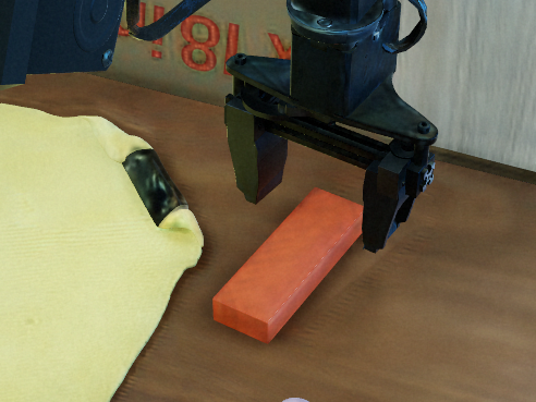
(1) check: width of the orange block < 0.64in?
Solution: Nope.
